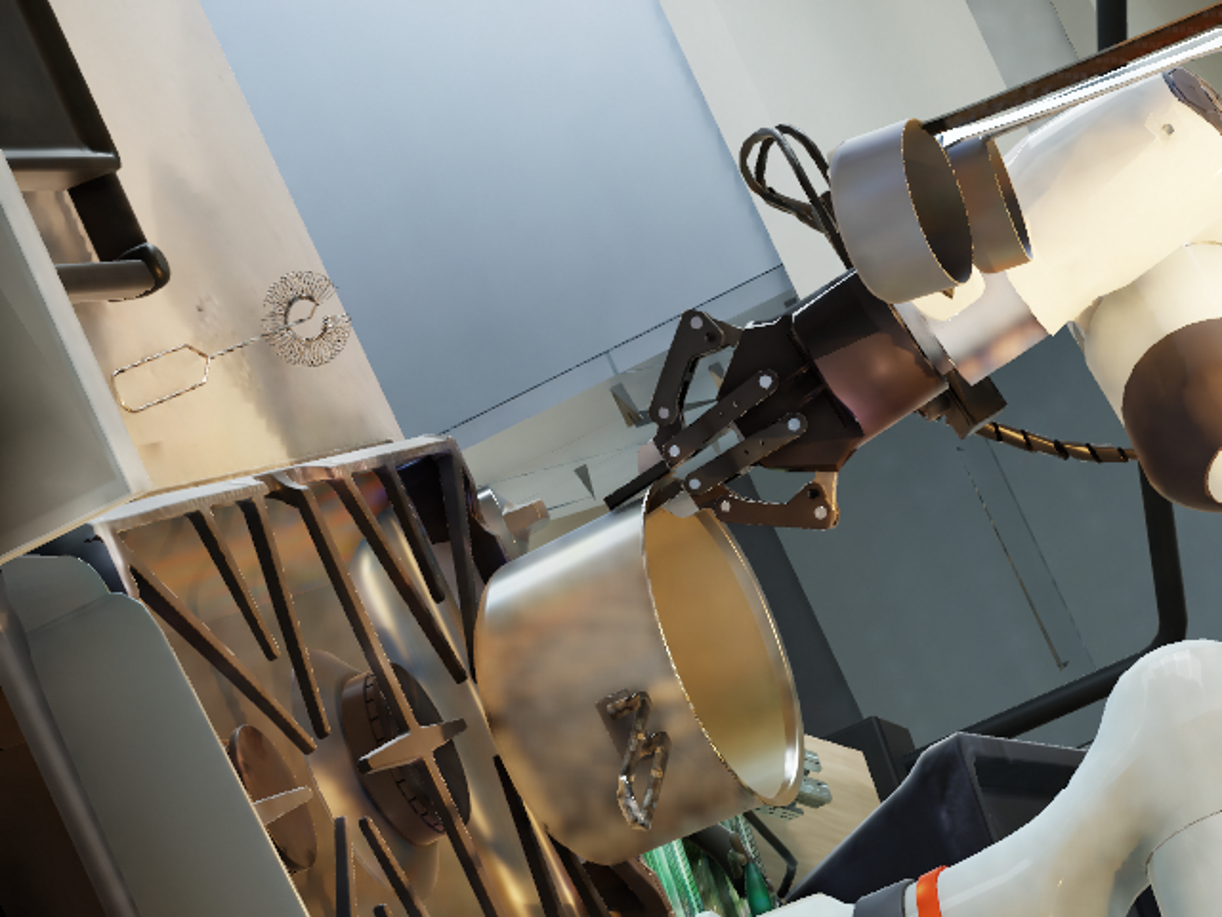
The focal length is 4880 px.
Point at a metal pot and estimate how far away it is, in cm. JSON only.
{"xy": [585, 646], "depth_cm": 234.3}
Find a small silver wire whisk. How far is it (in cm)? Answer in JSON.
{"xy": [325, 325], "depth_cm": 248.9}
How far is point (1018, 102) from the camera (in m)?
2.084
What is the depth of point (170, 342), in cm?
238.7
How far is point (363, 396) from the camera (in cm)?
260.6
